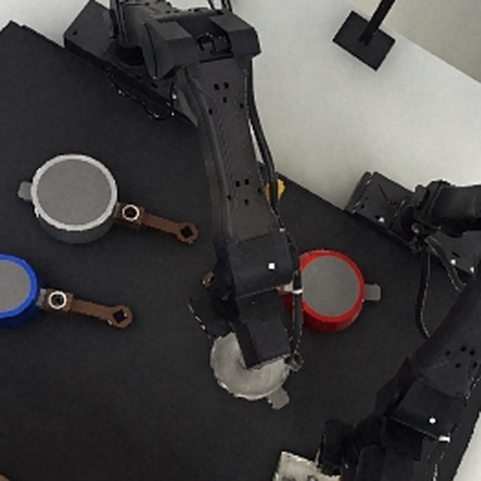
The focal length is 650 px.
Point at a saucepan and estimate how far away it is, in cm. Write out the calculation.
Position in the image: (64, 200)
Edge pixels: (47, 163), (104, 233)
Apparent span = sqrt((104 - 47)**2 + (233 - 163)**2) = 90 px
Real span ~ 12.7 cm
Depth = focal length * real span / apparent span = 650 * 12.7 / 90 = 91.7 cm
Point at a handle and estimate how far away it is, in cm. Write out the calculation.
Position in the image: (139, 222)
Edge pixels: (119, 212), (197, 235)
Apparent span = sqrt((197 - 119)**2 + (235 - 212)**2) = 81 px
Real span ~ 12.3 cm
Depth = focal length * real span / apparent span = 650 * 12.3 / 81 = 98.7 cm
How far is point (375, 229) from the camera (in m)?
1.099
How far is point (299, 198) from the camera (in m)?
1.085
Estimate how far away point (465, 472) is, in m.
1.068
